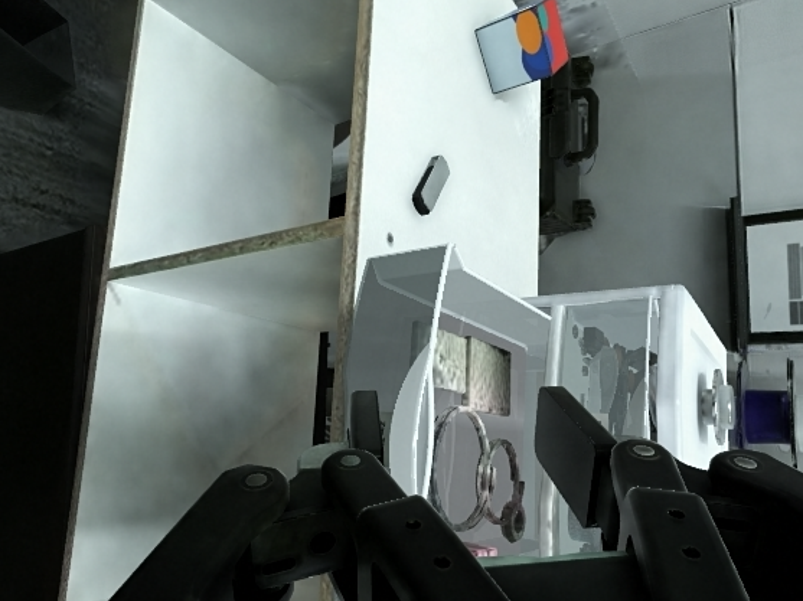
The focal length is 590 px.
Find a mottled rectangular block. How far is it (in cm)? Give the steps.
Position in the image: (482, 385)
Edges: (475, 525), (483, 341)
Span in pixels = sqrt((483 - 475)^2 + (525 - 341)^2) = 184 px
True span ≈ 10.5 cm
Distance from the camera = focal length * true span / span in pixels = 590 * 10.5 / 184 = 33.7 cm
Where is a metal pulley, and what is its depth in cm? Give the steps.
Position in the image: (714, 414)
Edges: (717, 369), (717, 444)
Span in pixels = 444 - 369 = 75 px
True span ≈ 4.3 cm
Distance from the camera = focal length * true span / span in pixels = 590 * 4.3 / 75 = 33.8 cm
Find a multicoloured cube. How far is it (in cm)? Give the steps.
Position in the image: (521, 41)
Edges: (481, 57), (562, 32)
Span in pixels = sqrt((562 - 481)^2 + (57 - 32)^2) = 85 px
True span ≈ 7.7 cm
Distance from the camera = focal length * true span / span in pixels = 590 * 7.7 / 85 = 53.4 cm
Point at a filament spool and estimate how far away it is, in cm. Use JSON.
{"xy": [761, 411], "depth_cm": 96.1}
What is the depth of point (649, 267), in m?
1.339
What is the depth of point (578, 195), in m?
1.461
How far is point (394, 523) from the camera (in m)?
0.092
